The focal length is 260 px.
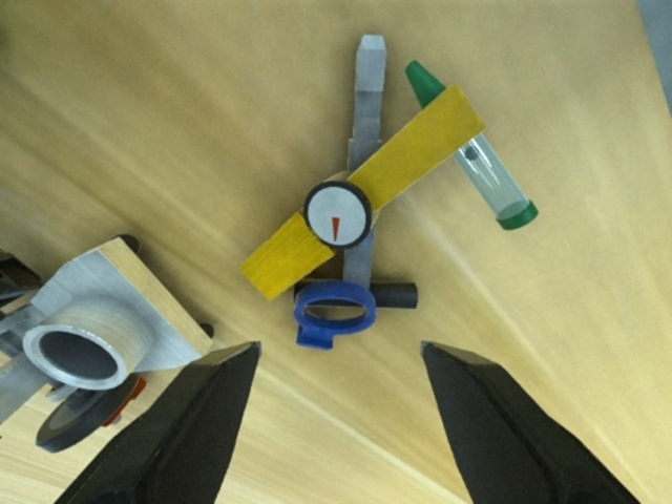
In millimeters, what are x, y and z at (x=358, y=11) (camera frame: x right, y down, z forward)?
(7, -79, 84)

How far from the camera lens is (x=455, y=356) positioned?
67mm

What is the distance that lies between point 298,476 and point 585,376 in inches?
9.74

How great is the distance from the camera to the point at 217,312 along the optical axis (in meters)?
0.147

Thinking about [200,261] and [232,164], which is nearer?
[232,164]

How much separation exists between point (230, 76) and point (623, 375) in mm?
274

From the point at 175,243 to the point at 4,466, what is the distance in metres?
0.340

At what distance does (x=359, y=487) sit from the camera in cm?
24.8

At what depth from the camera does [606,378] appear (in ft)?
0.543

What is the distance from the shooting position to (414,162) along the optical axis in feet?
0.237

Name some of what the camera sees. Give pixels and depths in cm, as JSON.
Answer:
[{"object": "yellow bar", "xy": [459, 129], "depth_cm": 6.6}, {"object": "hoop", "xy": [315, 329], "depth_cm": 12.8}, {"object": "wheel", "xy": [75, 421], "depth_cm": 13.0}]

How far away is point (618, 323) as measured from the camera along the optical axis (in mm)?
144

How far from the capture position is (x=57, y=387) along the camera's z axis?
0.136 meters

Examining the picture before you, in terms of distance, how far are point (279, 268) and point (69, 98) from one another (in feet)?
0.338

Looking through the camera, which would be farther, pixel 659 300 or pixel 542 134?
pixel 659 300

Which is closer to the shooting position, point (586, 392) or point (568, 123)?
point (568, 123)

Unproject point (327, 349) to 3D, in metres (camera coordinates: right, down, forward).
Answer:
(-0.005, 0.052, 0.135)

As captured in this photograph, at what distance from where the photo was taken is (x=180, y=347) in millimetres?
128
